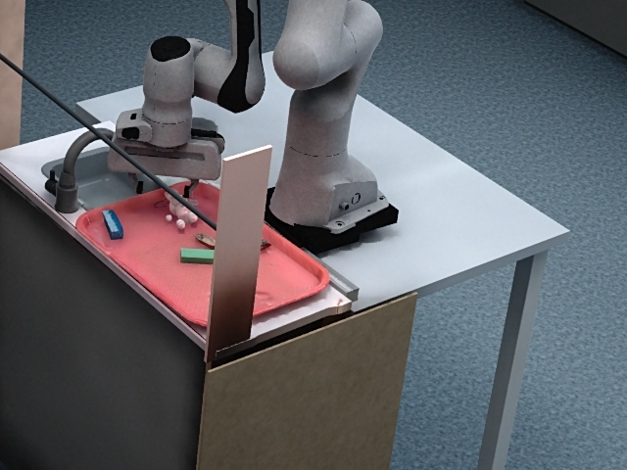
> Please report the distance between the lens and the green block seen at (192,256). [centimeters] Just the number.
339
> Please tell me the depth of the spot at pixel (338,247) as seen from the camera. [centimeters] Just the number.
353
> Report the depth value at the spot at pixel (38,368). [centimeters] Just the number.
369
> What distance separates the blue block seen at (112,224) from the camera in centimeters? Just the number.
343
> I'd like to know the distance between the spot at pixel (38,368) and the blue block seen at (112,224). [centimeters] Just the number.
41
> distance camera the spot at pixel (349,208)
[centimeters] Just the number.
351
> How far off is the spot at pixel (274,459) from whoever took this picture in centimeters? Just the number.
339
